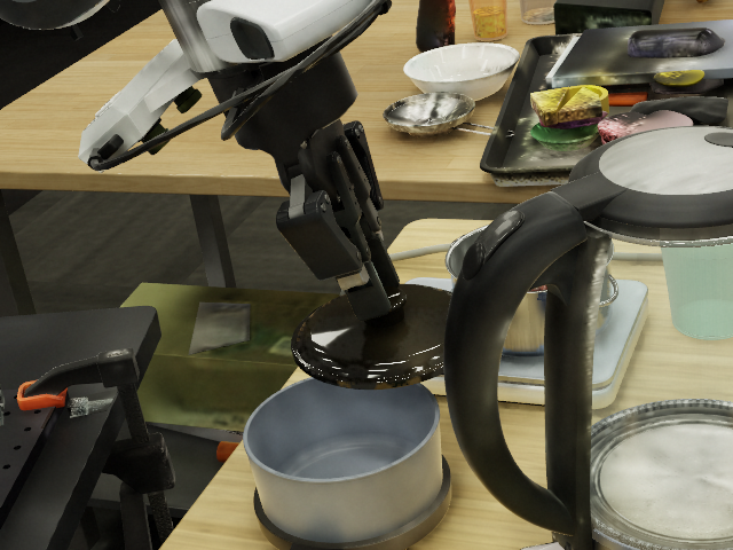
distance from camera to the white bowl at (497,62)? (Unit: meters) Use a full sentence.
Along the camera's viewing axis, the white bowl at (497,62) is 1.77 meters out.

How much farther from the viewer is the yellow wedges at (551,112) than point (534,230)? (Unit: meters) Use a full sentence.
With point (534,230) set to zero depth, the yellow wedges at (551,112) sit at 0.85 meters.

What's the additional depth of point (166,309) compared with point (441,9)? (Unit: meters) Use a full sentence.
With point (441,9) set to zero depth, point (166,309) sits at 0.34 meters.

Can you tell if the shallow metal pan at (423,115) is more than 0.8 meters away from the camera?
yes

Tell me how far into the scene point (247,481) sits, measured from the camera. (Unit: meters) Use a full sentence.
The distance from the camera to point (247,481) is 0.87 meters.

How far is the white bowl at (497,62) from the shallow metal pan at (423,115)? (Unit: meters) Use a full sentence.
From the white bowl at (497,62) to the shallow metal pan at (423,115) it is 0.17 meters.

What is the depth value of point (471,185)? (Unit: meters) Use a full sentence.
Point (471,185) has a depth from the camera of 1.49 meters.

What's the z-distance of point (189,150) from the camera? (Unit: meters) Use a full sentence.
By my estimate, point (189,150) is 1.71 meters from the camera.

